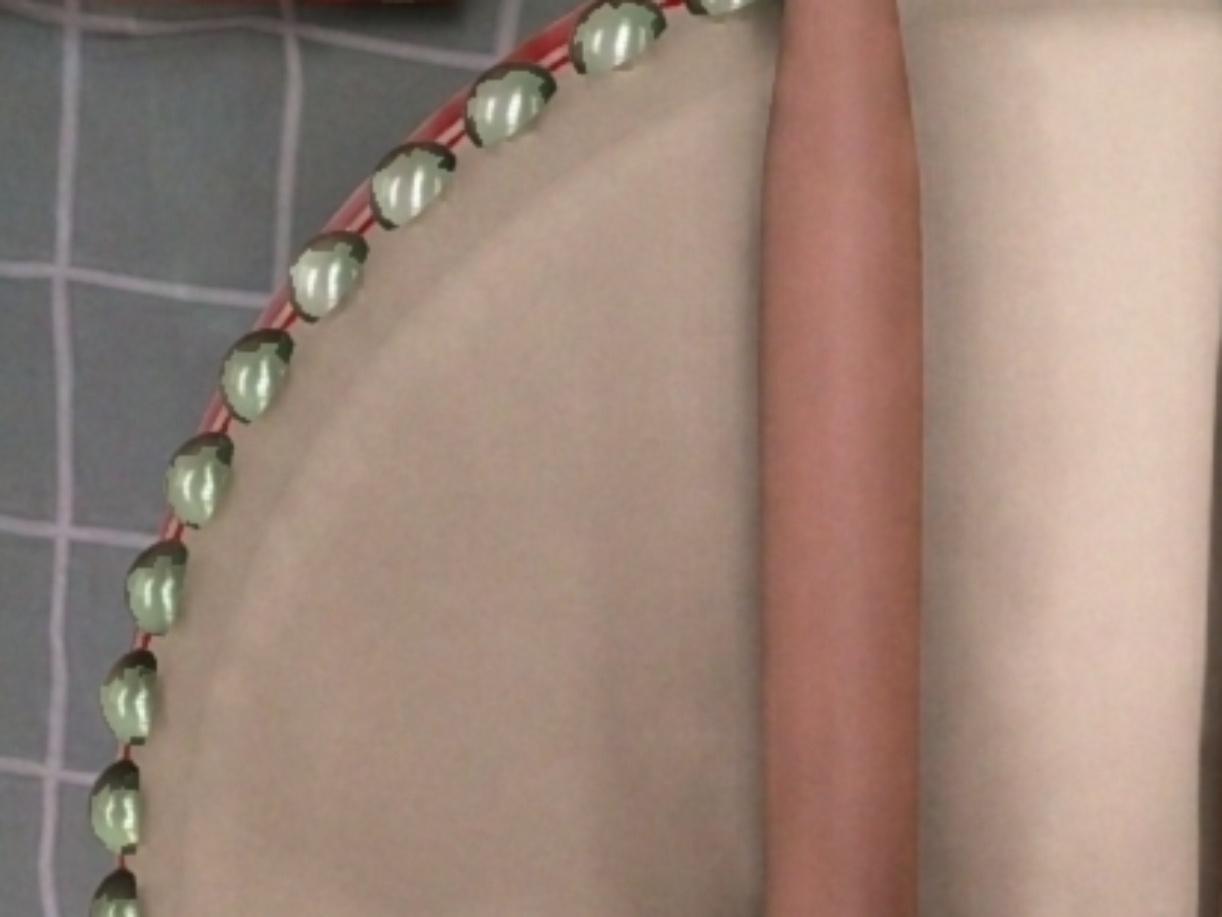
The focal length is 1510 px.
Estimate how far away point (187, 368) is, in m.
0.280
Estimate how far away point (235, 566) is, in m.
0.152
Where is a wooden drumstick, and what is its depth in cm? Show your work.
Position in the image: (824, 814)
Endpoints: (761, 514), (922, 514)
Span in the image = 922 - 761 = 161 px
True span ≈ 1.5 cm
Distance = focal length · true span / span in the image = 1510 · 1.5 / 161 = 14.1 cm
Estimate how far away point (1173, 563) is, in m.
0.148
